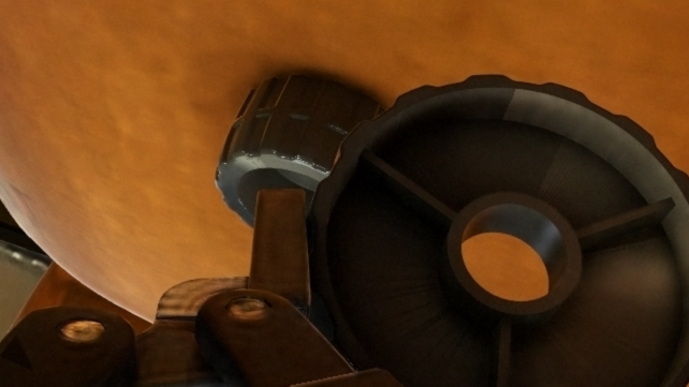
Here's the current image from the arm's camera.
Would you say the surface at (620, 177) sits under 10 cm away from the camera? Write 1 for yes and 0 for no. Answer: 0
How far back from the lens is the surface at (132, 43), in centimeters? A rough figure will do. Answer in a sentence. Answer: The surface at (132, 43) is at a depth of 35 cm.
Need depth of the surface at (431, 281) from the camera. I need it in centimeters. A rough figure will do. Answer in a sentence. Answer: The surface at (431, 281) is at a depth of 16 cm.
